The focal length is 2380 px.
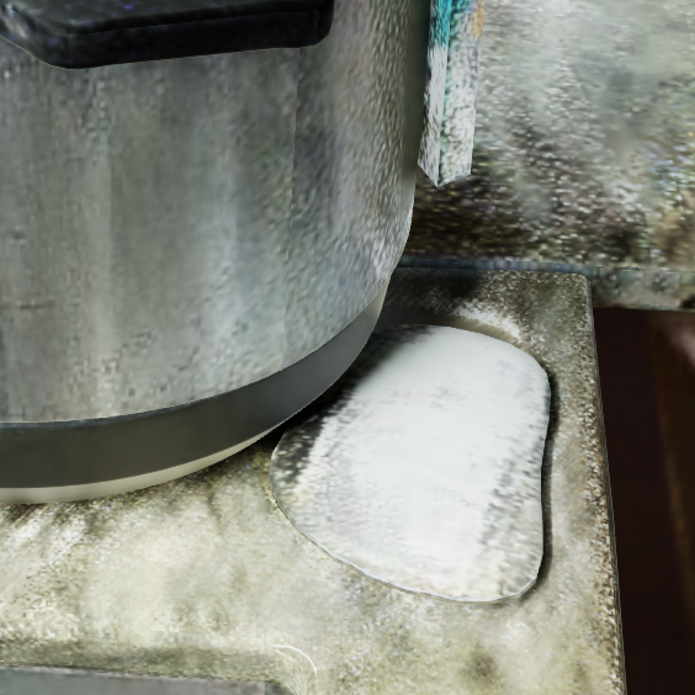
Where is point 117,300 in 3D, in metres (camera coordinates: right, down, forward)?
(-0.064, -0.013, 0.660)

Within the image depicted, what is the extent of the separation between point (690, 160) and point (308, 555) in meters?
0.253

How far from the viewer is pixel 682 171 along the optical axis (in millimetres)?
872

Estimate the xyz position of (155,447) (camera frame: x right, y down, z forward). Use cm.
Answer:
(-5.6, 3.0, 70.0)

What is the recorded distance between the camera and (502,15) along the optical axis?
37.68 inches

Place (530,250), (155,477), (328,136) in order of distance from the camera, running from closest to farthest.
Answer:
(328,136) → (155,477) → (530,250)

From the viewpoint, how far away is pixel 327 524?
712mm

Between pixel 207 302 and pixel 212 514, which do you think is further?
pixel 212 514

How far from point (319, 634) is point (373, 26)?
0.571 feet

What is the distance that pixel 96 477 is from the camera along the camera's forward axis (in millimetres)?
702

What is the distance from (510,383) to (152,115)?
18.7cm

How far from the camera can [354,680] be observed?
67.1 cm

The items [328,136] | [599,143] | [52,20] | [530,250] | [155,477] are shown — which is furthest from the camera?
[599,143]

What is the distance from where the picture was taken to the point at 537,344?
2.605 feet

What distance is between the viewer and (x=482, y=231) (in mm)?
838

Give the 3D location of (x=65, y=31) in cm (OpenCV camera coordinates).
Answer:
(-6.8, -7.6, 57.6)

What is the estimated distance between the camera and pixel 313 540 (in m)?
0.710

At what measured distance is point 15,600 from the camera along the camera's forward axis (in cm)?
69.2

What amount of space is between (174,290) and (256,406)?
6.1 centimetres

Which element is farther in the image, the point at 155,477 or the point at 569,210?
the point at 569,210

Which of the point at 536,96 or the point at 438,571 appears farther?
the point at 536,96

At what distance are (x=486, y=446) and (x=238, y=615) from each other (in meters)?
0.101

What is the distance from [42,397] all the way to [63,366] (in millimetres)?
12
